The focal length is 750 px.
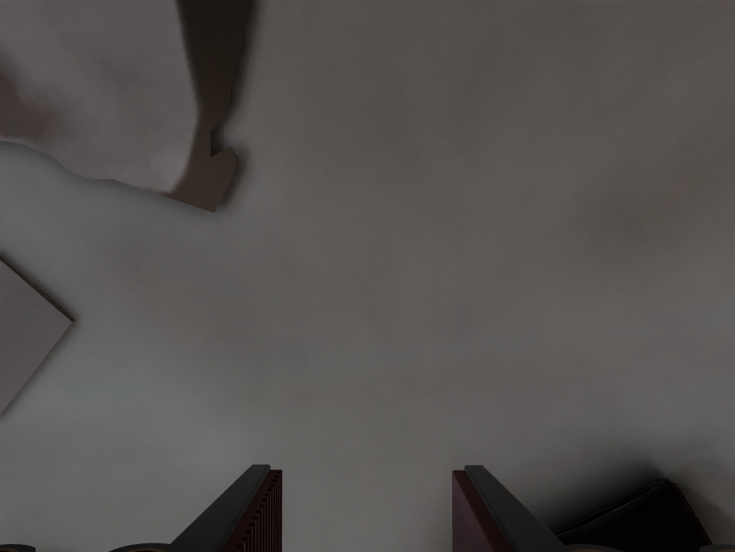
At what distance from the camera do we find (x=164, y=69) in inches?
8.80

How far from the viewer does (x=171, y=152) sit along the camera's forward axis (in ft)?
0.75

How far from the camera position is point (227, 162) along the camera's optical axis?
0.750ft

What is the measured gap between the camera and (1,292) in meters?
0.24

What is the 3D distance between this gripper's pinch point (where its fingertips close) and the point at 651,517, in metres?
0.11

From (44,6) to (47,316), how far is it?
9.6 cm

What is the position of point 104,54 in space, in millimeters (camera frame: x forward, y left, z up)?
(223, 78, 66)

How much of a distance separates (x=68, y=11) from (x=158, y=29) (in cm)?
2.7

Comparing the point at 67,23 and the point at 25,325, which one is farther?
the point at 25,325

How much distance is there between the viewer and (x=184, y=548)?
11.6cm

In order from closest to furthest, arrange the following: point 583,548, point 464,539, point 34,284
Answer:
point 583,548
point 464,539
point 34,284

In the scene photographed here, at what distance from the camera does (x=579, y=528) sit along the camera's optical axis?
0.25 m

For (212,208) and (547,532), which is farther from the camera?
(212,208)

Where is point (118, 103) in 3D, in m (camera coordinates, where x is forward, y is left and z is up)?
(0.226, 0.075, 0.052)

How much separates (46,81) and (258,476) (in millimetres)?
139

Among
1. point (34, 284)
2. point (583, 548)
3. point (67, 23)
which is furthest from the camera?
point (34, 284)

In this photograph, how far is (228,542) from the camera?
0.402 feet

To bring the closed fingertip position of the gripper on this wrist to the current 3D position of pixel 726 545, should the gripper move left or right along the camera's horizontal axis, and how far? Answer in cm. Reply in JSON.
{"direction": "right", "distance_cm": 5.0}

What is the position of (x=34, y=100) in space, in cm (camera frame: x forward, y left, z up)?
(22.7, 10.1, 5.3)

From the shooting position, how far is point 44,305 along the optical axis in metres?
0.24

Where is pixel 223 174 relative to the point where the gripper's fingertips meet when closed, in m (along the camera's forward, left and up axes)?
(0.053, 0.044, 0.087)

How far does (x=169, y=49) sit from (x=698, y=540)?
0.723ft

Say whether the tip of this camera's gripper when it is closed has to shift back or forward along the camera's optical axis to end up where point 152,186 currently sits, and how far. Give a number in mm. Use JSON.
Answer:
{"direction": "forward", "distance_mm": 55}

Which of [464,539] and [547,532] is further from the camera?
[464,539]

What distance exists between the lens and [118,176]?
231mm

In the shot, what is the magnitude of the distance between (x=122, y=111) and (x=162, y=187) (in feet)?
0.08
